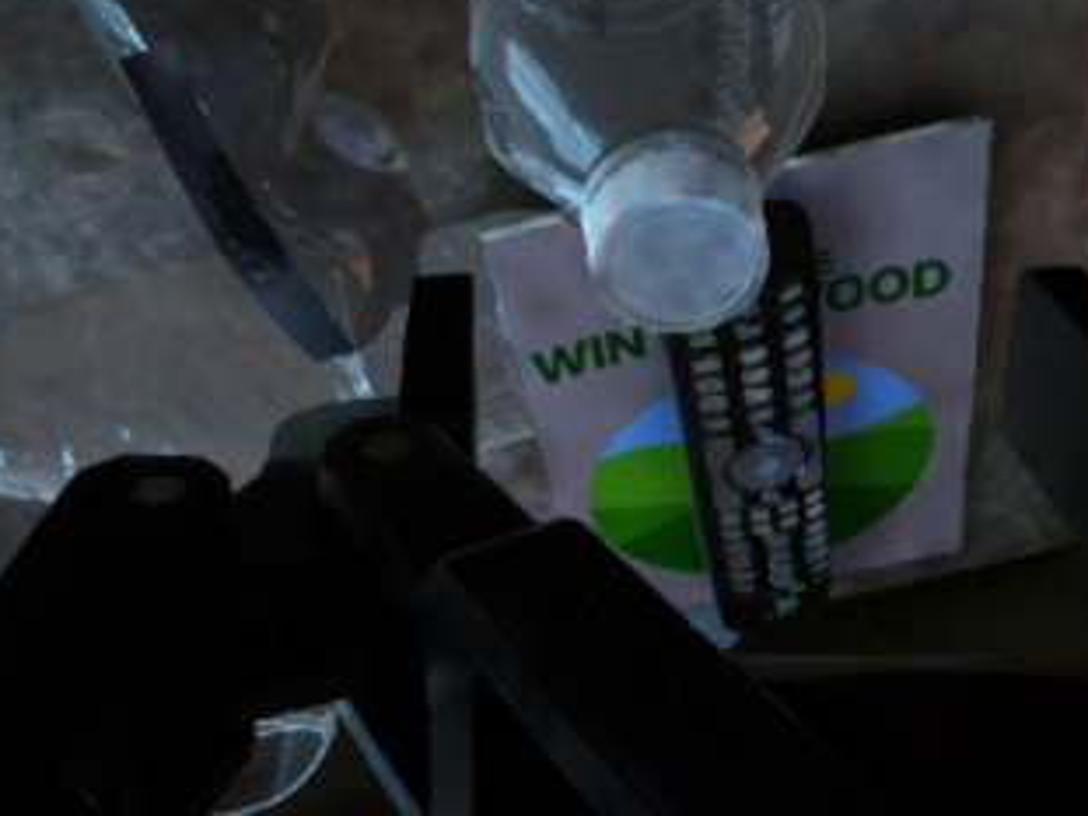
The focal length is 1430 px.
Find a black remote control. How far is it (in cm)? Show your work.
Pixel: (746, 457)
Edges: (678, 421), (824, 413)
Size in the image = √((824 − 678)² + (421 − 413)²) = 146 px
Actual size ≈ 4.9 cm
Distance from the camera = focal length × actual size / size in the image = 1430 × 4.9 / 146 = 48.0 cm
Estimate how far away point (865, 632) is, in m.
0.580
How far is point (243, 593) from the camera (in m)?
0.115
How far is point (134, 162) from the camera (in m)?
0.447
